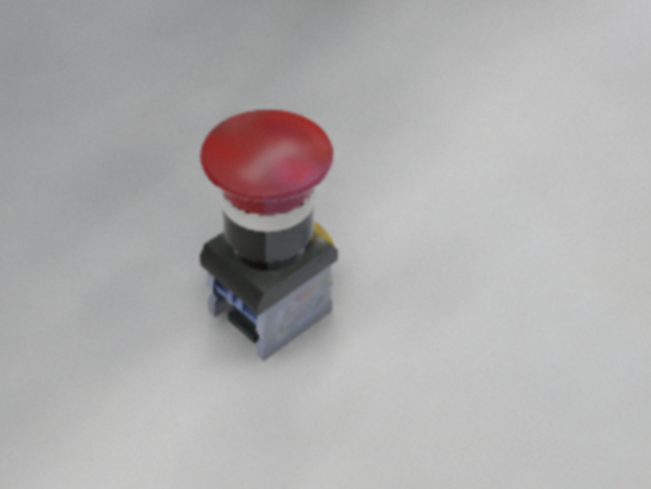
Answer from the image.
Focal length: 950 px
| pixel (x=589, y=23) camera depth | 18.2 inches |
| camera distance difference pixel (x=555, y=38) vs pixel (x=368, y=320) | 4.8 inches |
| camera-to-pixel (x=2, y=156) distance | 15.1 inches |
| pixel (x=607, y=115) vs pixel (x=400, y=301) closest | Pixel (x=400, y=301) |
